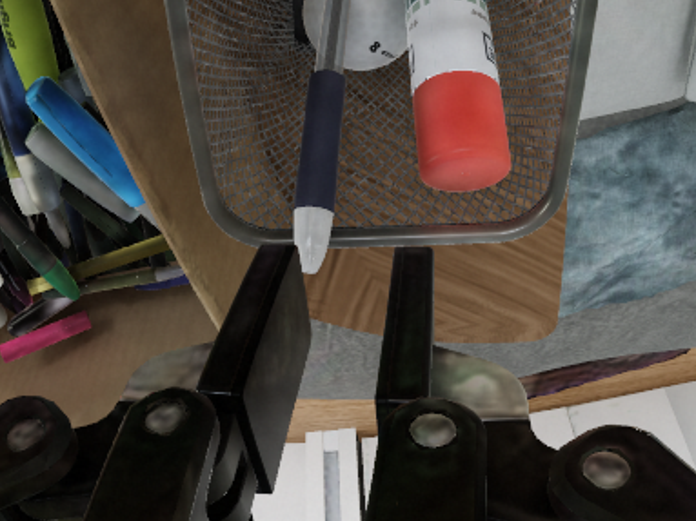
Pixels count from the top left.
how far away is the dark blue pen at column 317, row 182 from the camera in this shot 0.169 metres.
is point column 69, row 124 nearer to camera compared to point column 564, row 146 No.
am i right that point column 149, row 438 is further from camera than point column 584, row 138 No.
